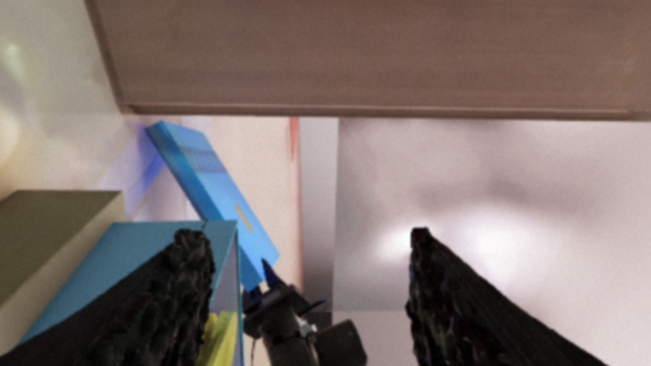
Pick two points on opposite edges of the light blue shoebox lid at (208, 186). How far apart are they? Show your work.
True size ≈ 29.4 cm
Edge pixels: (167, 121), (265, 276)
Size in the image = √((265 - 167)² + (276 - 121)²) = 183 px
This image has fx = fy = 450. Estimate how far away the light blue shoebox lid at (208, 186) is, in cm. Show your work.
Distance from the camera = focal length × true size / size in the image = 450 × 29.4 / 183 = 72.3 cm
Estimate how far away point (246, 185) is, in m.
1.630
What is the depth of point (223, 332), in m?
0.368
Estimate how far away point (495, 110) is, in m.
0.648
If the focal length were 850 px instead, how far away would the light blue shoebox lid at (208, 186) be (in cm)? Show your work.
Distance from the camera = focal length × true size / size in the image = 850 × 29.4 / 183 = 136.6 cm
